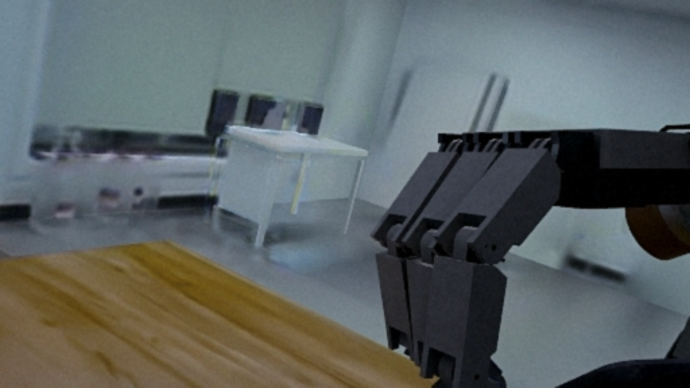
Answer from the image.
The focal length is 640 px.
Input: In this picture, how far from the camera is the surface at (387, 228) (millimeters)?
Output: 357mm.
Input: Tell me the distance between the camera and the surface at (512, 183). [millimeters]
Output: 290mm.
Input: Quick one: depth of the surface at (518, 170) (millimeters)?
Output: 295mm.
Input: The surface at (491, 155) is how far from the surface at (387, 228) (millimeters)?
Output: 71mm.
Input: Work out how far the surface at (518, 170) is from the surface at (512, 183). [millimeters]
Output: 9mm.
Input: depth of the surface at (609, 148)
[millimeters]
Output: 307mm.
